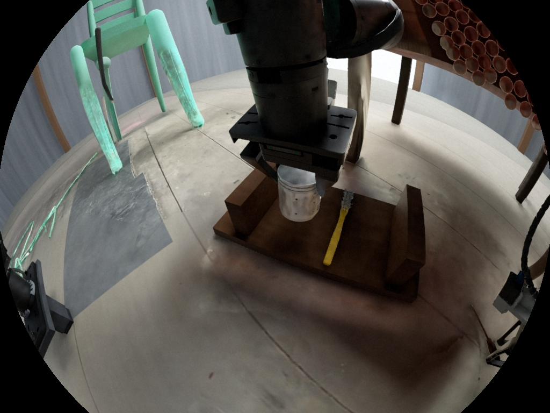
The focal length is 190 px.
Where along the depth axis is the yellow handled wire brush at (328, 254), counting from the camera? In meters, please. Digits only.

0.237

What is the direct line distance between the yellow handled wire brush at (328, 254) and the spot at pixel (267, 159)? In meters, please. Digits only.

0.148

Is it the spot at pixel (347, 109) or the spot at pixel (300, 194) that's farther from the camera?

spot at pixel (300, 194)

